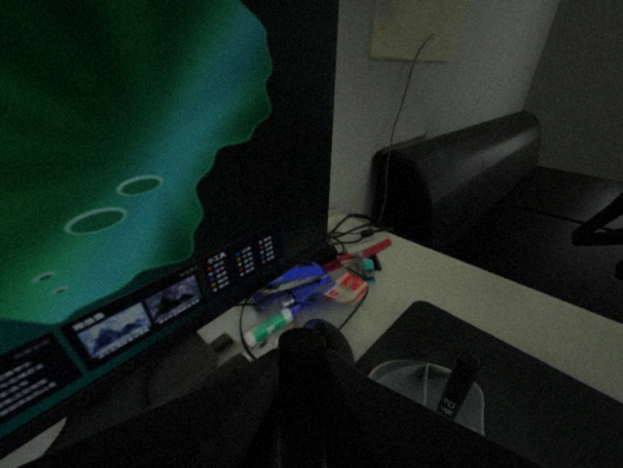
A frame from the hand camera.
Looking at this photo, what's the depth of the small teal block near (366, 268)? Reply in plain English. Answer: Depth: 49.8 centimeters.
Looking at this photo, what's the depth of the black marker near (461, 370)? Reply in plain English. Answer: Depth: 20.4 centimeters.
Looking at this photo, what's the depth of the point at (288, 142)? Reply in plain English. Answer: Depth: 30.5 centimeters.
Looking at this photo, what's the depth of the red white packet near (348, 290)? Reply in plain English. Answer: Depth: 46.2 centimeters.
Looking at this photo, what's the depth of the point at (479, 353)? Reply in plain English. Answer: Depth: 37.9 centimeters.
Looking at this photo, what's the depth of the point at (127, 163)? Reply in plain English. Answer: Depth: 19.5 centimeters.
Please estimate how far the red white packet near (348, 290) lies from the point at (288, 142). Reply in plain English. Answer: Roughly 25.6 centimeters.
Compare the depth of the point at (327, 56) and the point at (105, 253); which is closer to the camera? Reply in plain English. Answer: The point at (105, 253) is closest.
